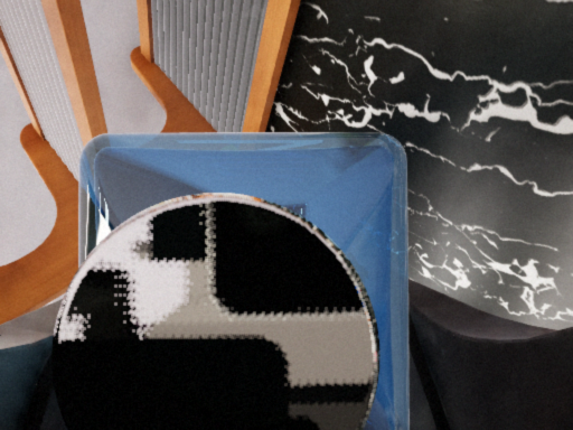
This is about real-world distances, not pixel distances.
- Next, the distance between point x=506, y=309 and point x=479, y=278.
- 0.026 meters.
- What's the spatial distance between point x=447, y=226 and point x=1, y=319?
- 0.319 meters.
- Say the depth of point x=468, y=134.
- 0.243 meters.
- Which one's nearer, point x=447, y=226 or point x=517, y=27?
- Point x=517, y=27.
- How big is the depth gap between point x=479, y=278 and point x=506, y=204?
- 0.044 meters.
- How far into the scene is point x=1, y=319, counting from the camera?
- 0.315 meters.
